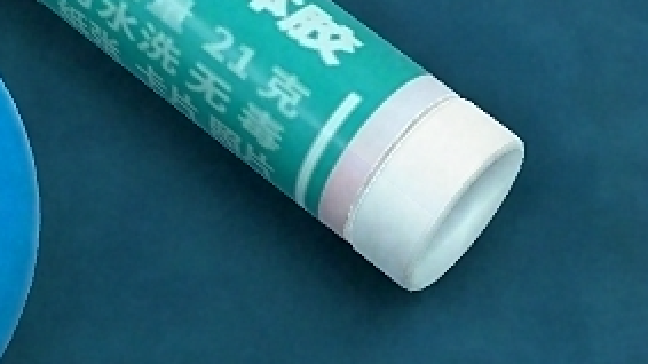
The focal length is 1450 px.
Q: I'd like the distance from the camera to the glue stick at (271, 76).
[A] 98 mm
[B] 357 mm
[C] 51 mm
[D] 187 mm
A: D
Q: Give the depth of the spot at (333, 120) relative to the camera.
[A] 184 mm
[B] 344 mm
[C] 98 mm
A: A
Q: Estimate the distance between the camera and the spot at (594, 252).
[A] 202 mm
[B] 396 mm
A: A
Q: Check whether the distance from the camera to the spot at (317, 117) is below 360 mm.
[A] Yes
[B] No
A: A
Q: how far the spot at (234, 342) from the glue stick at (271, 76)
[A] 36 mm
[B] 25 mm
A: A
